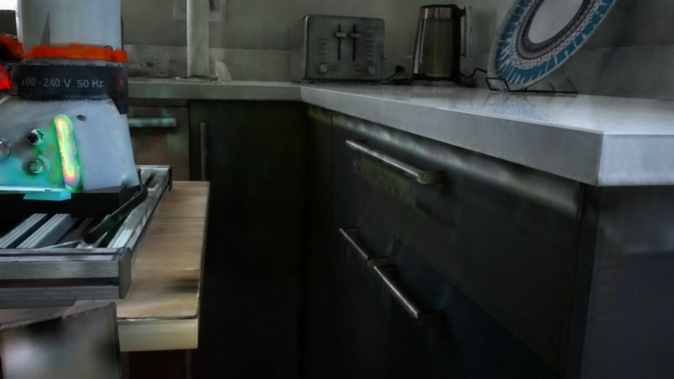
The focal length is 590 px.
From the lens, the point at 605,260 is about 16.3 inches away.
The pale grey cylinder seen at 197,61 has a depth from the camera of 66.2 inches.
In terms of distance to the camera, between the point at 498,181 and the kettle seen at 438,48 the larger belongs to the kettle seen at 438,48.
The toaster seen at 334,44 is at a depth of 69.8 inches.
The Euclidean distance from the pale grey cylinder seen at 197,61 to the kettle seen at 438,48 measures 29.1 inches.
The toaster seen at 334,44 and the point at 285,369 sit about 37.1 inches from each other.
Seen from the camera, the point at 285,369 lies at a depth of 62.5 inches.
